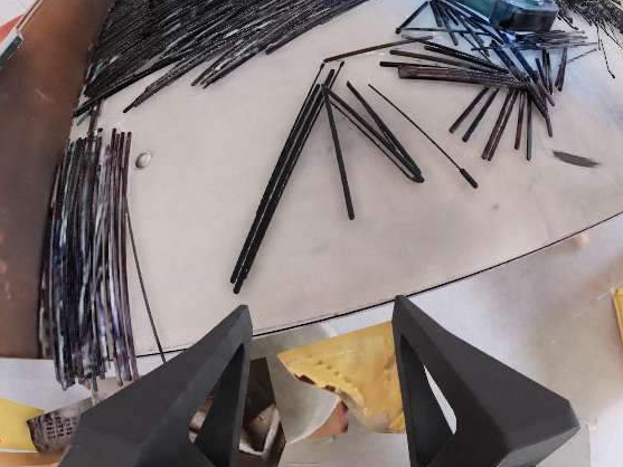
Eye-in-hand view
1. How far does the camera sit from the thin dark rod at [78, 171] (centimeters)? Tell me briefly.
Around 21.4 cm.
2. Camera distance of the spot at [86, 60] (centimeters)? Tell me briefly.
That's 29.4 cm.
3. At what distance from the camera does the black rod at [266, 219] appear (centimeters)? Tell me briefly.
That's 18.4 cm.
